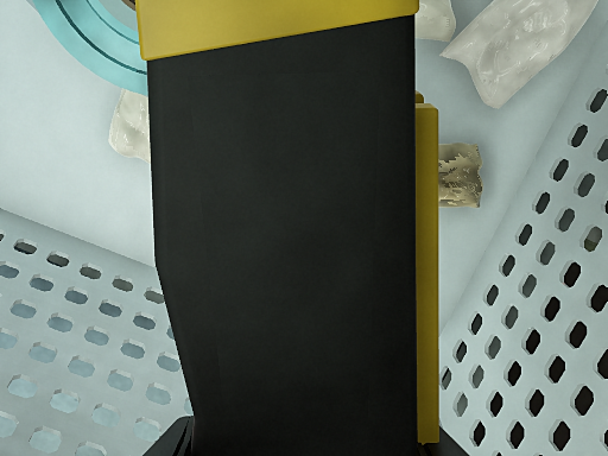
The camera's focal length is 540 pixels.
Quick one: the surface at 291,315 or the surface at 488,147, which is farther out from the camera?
The surface at 488,147.
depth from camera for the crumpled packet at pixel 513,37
215 mm.
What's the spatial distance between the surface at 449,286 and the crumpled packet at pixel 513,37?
114 mm.
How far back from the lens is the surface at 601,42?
226 mm.
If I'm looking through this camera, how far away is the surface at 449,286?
259 mm.
